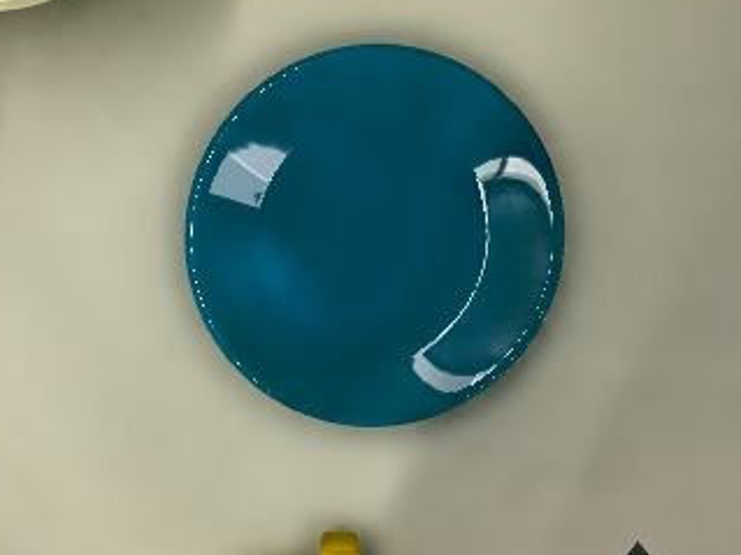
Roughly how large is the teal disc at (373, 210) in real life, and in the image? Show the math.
Real size ≈ 9.8 cm
Edges: (373, 44), (373, 426)
Size in the image = 426 − 44 = 382 px
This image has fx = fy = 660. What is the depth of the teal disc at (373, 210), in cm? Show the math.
Depth = focal length × real size / size in the image = 660 × 9.8 / 382 = 16.9 cm
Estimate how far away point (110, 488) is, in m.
0.19
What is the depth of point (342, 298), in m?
0.18
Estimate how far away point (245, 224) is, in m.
0.18
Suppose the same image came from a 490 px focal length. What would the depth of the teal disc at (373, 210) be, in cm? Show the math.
Depth = focal length × real size / size in the image = 490 × 9.8 / 382 = 12.6 cm
